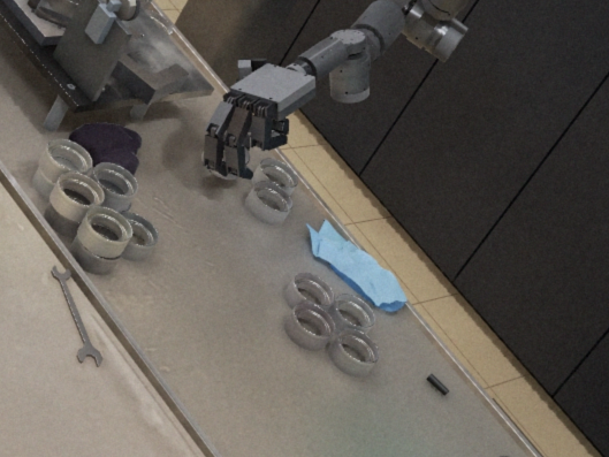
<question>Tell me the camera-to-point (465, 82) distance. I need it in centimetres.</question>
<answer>408 centimeters</answer>
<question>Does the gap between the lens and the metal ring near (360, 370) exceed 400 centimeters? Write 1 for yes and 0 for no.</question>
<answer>0</answer>
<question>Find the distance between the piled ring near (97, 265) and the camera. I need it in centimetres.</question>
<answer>228 centimeters</answer>
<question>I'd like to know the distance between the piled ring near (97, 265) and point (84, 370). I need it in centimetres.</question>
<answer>20 centimeters</answer>
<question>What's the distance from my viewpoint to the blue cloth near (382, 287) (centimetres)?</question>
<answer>257 centimeters</answer>
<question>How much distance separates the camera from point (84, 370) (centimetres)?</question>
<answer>214 centimeters</answer>
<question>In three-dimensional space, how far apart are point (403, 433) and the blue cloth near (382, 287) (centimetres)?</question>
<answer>29 centimeters</answer>
